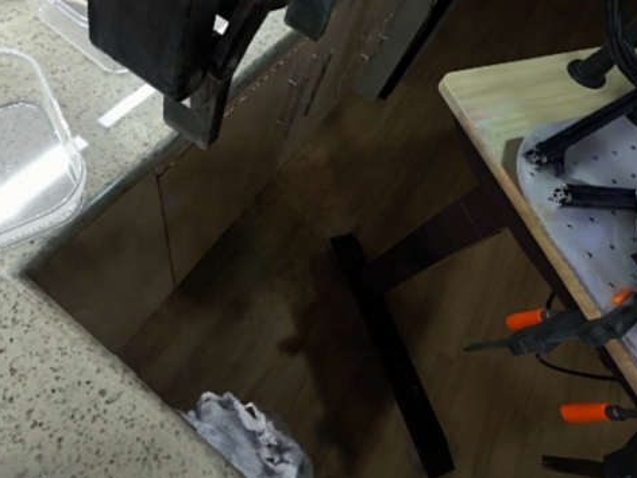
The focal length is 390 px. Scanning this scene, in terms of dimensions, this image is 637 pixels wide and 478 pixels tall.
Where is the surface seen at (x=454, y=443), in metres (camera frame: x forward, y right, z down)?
(1.274, 0.355, 0.555)

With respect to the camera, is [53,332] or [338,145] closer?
[53,332]

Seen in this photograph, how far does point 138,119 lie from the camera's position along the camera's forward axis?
38.4 cm

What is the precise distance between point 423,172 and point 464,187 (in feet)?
0.572

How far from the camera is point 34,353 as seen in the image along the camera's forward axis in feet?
0.951

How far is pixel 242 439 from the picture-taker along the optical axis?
16.44 inches

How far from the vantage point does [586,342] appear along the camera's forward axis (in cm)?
52.0

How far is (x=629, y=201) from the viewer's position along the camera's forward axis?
57.9cm

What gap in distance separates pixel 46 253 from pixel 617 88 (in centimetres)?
89.6

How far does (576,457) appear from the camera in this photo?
1.376m

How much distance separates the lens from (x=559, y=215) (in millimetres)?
574

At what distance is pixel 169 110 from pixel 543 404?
155.0cm

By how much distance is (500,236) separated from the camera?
159.6 centimetres

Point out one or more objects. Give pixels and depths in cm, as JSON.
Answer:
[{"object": "cabinet door", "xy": [230, 165], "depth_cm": 74.7}]

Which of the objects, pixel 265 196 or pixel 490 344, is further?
pixel 265 196

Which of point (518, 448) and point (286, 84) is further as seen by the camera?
point (518, 448)

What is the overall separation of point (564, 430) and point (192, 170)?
1.383 meters

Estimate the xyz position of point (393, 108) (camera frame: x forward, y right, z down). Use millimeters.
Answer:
(1689, 305, -584)
